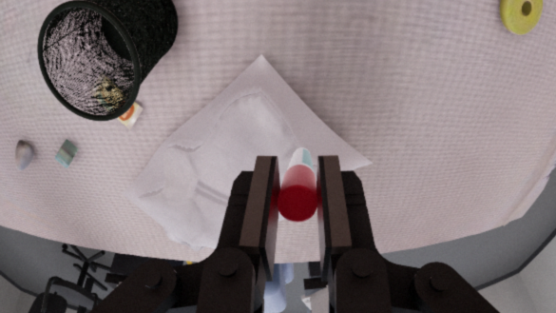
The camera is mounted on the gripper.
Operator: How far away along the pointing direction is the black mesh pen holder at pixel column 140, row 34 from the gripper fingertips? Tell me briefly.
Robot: Looks like 10.1 centimetres.
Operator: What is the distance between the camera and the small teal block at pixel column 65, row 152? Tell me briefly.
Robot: Its depth is about 28.2 centimetres.
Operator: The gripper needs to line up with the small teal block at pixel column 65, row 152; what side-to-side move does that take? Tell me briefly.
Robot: Around 31.1 centimetres to the left.
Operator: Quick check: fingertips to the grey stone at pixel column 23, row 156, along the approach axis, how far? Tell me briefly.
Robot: Roughly 12.7 centimetres.
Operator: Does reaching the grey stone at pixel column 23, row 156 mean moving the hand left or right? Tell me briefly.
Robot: Left!
